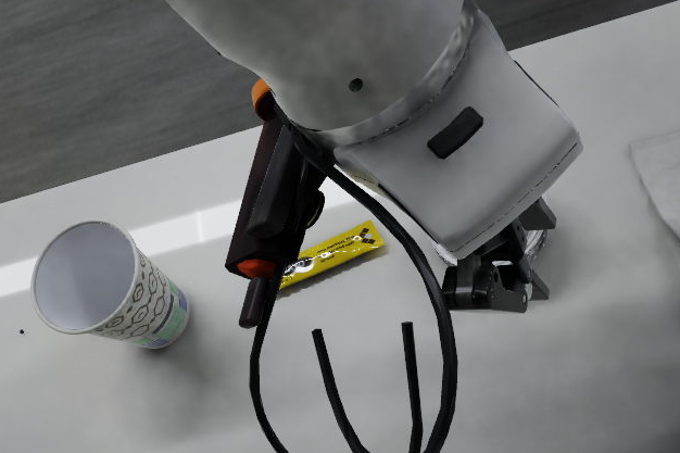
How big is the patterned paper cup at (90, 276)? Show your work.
Physical size ≈ 12.3 cm
Edge pixels: (33, 267), (184, 293)
Apparent size = sqrt((184 - 33)^2 + (293 - 267)^2) = 153 px
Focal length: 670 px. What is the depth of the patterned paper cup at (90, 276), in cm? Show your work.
Depth = focal length * physical size / apparent size = 670 * 12.3 / 153 = 53.9 cm
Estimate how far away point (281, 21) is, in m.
0.209
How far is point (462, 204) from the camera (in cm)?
24.3
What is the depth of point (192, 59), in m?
1.797
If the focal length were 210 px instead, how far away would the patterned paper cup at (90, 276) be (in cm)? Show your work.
Depth = focal length * physical size / apparent size = 210 * 12.3 / 153 = 16.9 cm
